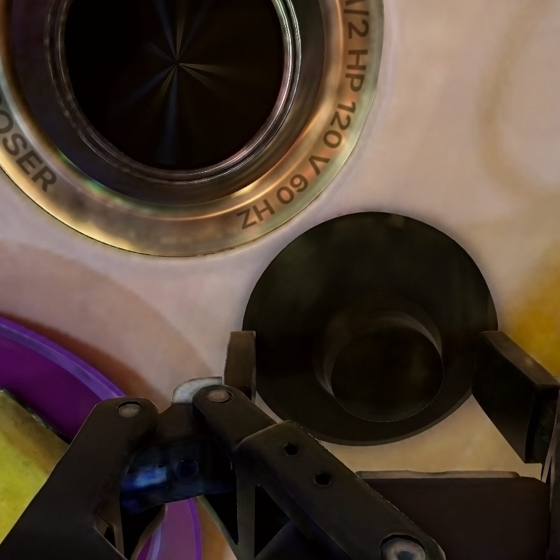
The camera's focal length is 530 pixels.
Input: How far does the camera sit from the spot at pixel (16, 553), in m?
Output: 0.073 m.
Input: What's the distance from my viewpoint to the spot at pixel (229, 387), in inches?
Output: 4.7 in.
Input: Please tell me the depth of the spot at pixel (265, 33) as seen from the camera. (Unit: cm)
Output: 18.8 cm.
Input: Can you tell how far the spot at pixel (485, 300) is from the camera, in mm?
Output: 170 mm.
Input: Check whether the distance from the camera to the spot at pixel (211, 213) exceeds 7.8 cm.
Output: Yes.
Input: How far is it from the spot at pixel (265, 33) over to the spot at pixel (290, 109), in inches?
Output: 1.1 in.
